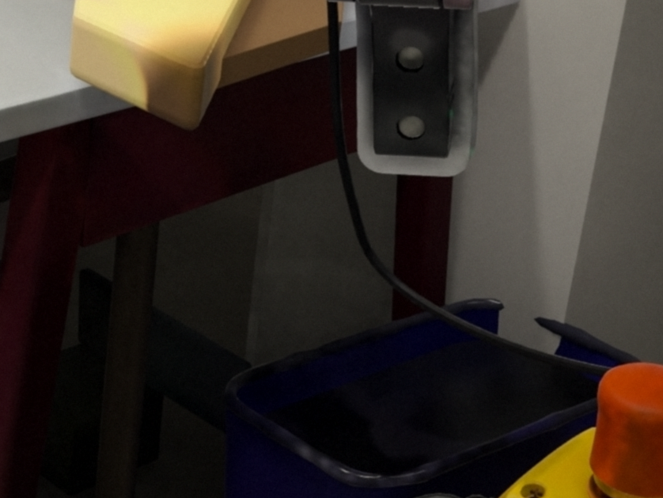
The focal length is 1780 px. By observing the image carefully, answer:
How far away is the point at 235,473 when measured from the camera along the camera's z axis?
1732 mm

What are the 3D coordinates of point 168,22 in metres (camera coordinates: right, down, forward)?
(-0.124, -0.173, 1.356)

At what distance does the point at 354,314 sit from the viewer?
6.916ft

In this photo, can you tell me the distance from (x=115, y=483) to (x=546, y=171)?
0.549 m

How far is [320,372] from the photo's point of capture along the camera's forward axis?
183.8 centimetres

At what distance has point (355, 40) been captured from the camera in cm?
165.5

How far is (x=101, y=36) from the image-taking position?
1.338m

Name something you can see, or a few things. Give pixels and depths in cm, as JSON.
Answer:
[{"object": "emergency stop button", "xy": [623, 453], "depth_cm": 58.4}]

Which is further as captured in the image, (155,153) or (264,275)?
(264,275)

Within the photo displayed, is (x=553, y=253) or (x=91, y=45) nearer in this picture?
(x=91, y=45)

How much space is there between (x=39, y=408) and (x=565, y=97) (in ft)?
2.111

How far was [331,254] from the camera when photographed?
2.108 meters

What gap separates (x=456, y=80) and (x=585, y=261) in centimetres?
157.9

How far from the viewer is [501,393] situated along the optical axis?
72.80 inches

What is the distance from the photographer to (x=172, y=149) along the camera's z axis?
1.540m

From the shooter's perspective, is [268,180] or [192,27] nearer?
[192,27]

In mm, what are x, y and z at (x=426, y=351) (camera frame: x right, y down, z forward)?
(103, 112, 1936)

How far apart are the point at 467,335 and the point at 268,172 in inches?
16.12
